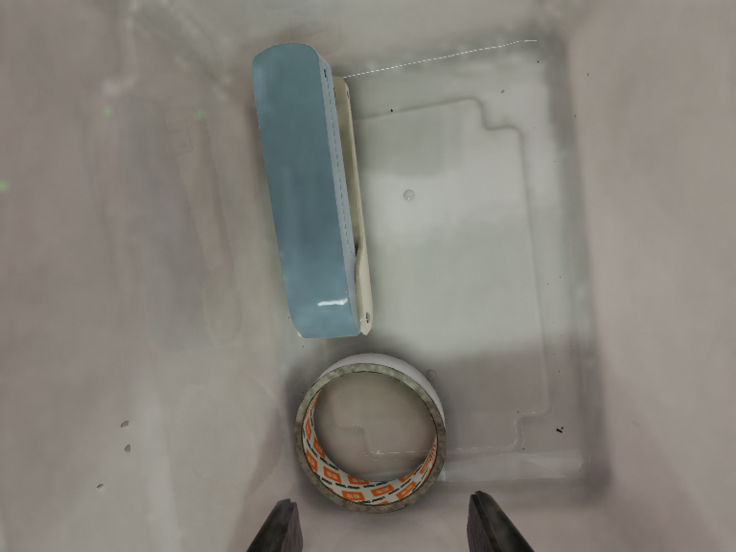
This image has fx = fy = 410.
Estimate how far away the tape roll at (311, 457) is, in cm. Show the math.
True span ≈ 9.3 cm
Edge pixels: (370, 352), (370, 513)
Span in pixels = 513 − 352 = 161 px
Distance from the camera = focal length × true span / span in pixels = 410 × 9.3 / 161 = 23.7 cm
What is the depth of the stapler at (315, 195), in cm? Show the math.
True span ≈ 14.0 cm
Edge pixels: (294, 43), (336, 337)
Span in pixels = √((336 − 294)² + (337 − 43)²) = 297 px
Distance from the camera = focal length × true span / span in pixels = 410 × 14.0 / 297 = 19.3 cm
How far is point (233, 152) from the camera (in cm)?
23.2
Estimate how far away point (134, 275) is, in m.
0.150
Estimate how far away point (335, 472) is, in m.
0.257
